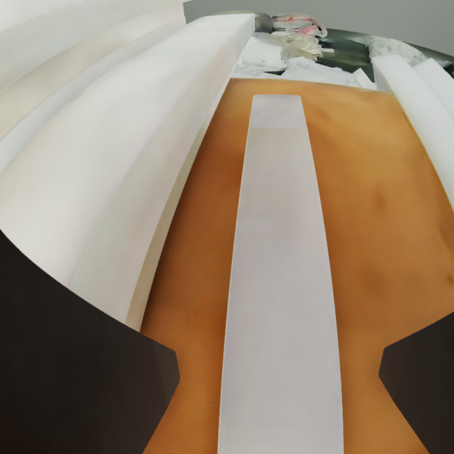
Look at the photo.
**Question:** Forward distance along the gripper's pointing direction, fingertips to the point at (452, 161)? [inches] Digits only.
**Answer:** 5.1

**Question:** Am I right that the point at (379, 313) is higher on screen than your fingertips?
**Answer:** yes

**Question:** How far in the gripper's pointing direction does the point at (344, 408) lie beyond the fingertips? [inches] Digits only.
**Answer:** 0.4

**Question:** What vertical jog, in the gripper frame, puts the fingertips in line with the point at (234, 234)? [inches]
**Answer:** up by 1.2

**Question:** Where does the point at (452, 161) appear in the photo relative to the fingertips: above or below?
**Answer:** above

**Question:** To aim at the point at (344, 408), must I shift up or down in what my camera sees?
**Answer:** down

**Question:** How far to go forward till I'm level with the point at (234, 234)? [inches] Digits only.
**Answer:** 2.8

